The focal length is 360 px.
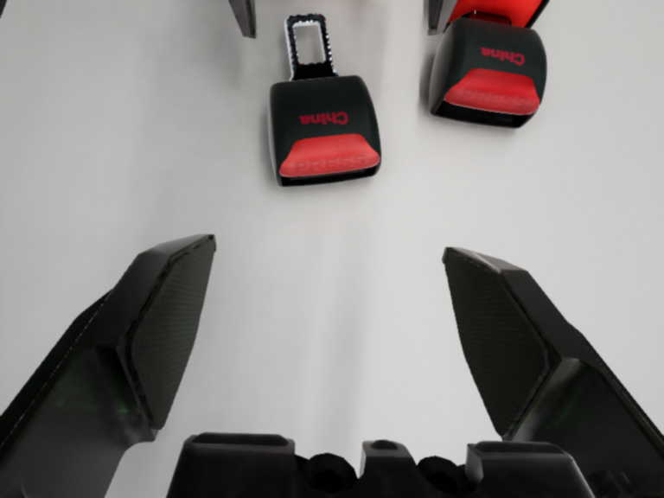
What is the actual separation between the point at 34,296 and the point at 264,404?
0.382 ft

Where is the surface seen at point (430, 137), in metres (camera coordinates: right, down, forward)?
(0.053, -0.060, 0.192)

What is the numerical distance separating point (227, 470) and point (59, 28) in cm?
25.0

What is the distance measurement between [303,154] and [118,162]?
0.10 m

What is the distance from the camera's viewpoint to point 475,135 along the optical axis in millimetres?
194

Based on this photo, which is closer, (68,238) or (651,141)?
(68,238)

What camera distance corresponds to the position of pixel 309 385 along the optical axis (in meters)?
0.16

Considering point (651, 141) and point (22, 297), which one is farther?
point (651, 141)

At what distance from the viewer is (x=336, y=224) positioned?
0.18 m

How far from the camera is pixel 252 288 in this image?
17.1 cm

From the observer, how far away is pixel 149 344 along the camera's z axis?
6.5 cm

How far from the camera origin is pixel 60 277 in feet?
0.54

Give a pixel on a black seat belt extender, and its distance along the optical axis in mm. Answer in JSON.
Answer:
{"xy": [309, 111], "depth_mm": 155}

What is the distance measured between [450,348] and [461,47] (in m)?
0.14

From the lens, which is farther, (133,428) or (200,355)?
(200,355)

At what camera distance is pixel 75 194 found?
17.3 cm

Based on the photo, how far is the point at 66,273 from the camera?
0.17 m

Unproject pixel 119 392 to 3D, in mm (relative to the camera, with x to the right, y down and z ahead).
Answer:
(-37, 25, 62)
